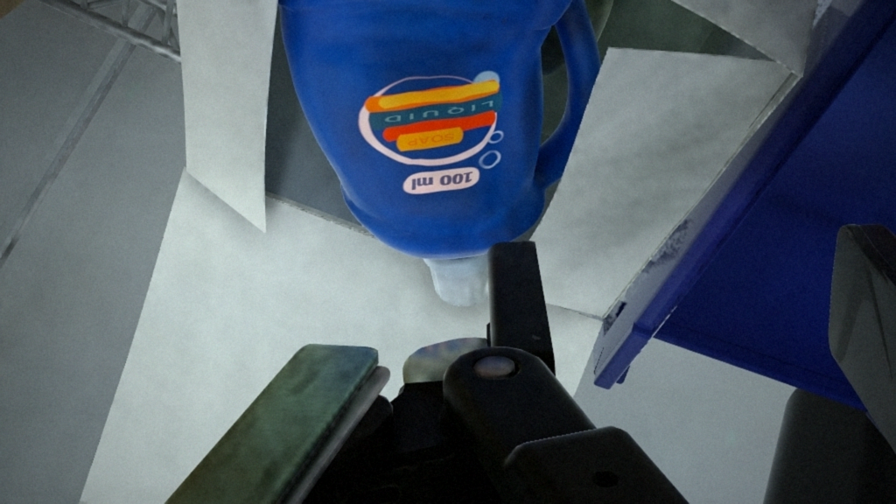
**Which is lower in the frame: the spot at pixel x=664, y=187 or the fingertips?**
the fingertips

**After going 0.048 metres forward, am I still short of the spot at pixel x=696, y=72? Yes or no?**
yes

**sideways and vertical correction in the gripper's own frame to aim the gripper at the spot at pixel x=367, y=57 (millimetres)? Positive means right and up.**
(-57, +18)

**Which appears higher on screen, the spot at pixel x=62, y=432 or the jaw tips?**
the jaw tips

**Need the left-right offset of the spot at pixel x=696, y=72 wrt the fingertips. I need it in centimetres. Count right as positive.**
+1.5

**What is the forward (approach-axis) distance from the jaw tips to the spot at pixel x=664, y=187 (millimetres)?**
90

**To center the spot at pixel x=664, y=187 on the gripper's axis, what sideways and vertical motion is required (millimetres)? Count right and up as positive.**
(+14, -16)

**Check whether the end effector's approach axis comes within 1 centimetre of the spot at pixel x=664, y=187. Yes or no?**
no

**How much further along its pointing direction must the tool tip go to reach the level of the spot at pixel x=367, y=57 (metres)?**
0.080

